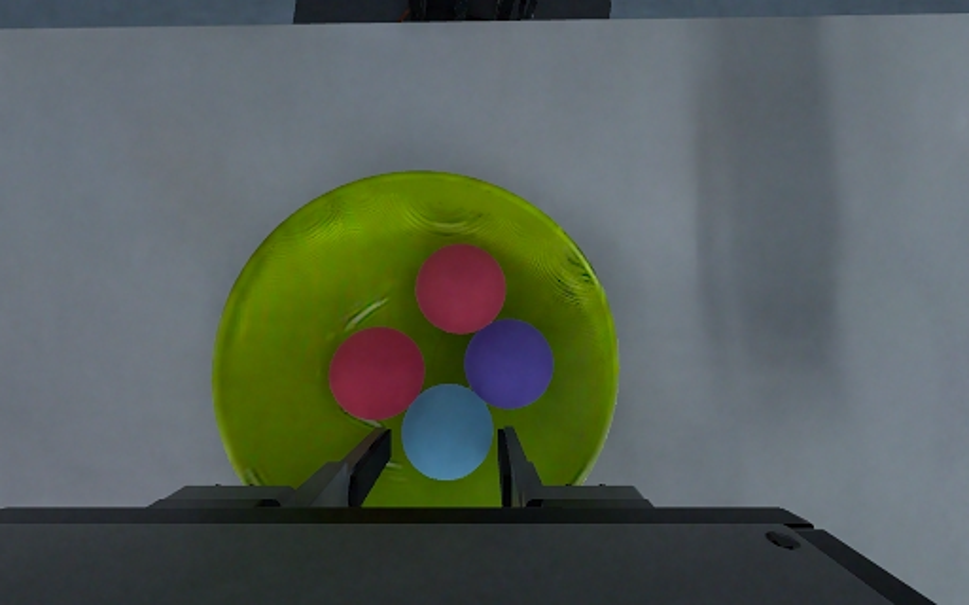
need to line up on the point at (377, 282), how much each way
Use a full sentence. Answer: The gripper is lined up with the point at (377, 282) once it moves 33 mm left and 71 mm up.
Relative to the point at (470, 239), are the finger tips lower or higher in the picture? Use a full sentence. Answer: In the picture, the finger tips appear lower than the point at (470, 239).
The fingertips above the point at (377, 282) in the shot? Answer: No.
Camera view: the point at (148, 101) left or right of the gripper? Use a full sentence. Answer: With respect to the fingers, the point at (148, 101) is located on the left.
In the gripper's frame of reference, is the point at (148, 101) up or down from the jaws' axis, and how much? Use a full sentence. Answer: In tool coordinates, the vertical delta from the gripper's pointing axis to the point at (148, 101) is 154 mm up.
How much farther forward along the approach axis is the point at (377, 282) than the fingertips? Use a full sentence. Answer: Counting only the direction the gripper points, the point at (377, 282) is ahead of the jaw tips by 11 mm.
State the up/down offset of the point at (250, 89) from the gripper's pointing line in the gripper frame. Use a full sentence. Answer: For the arm to point straight at the point at (250, 89), its up/down shift in the gripper's own frame is 163 mm up.
